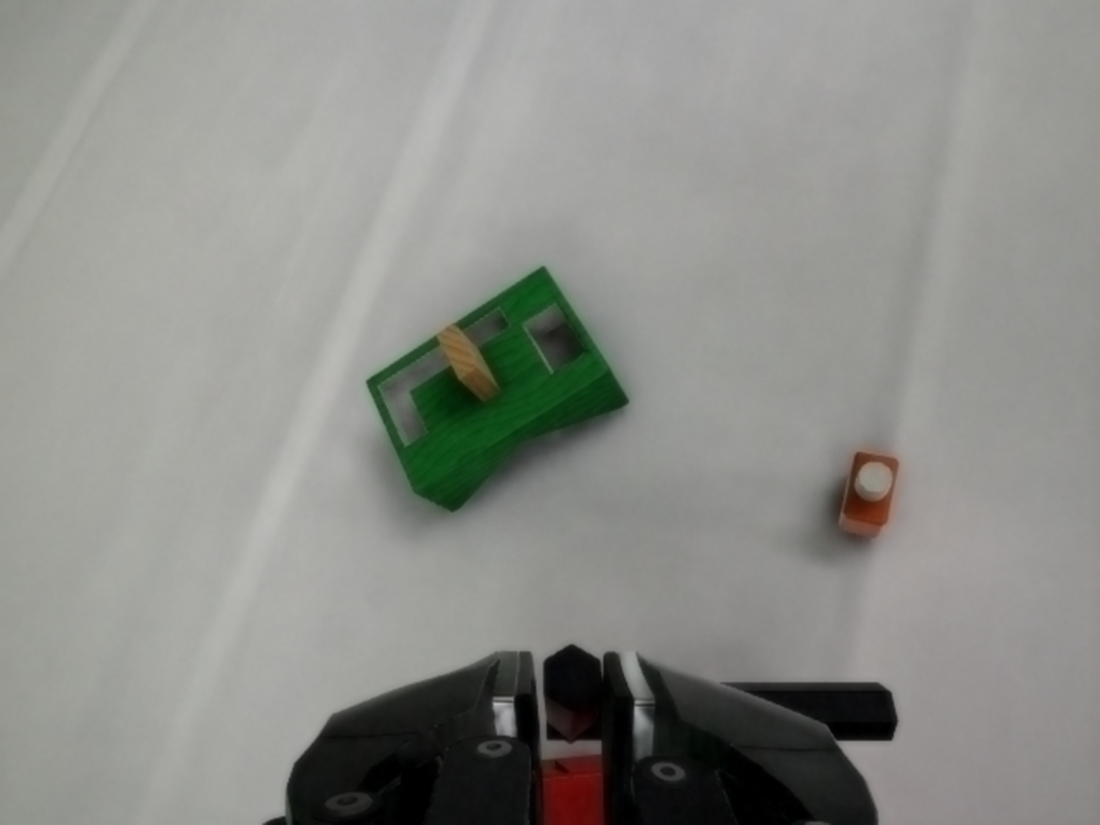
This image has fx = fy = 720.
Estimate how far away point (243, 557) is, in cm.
32.8
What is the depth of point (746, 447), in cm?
27.7
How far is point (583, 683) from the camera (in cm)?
9.9
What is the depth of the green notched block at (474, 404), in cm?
28.0
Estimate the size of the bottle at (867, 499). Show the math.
Actual size ≈ 2.9 cm
Opposite edges: (860, 534), (878, 453)
Apparent size = √((878 - 860)² + (534 - 453)²) = 83 px
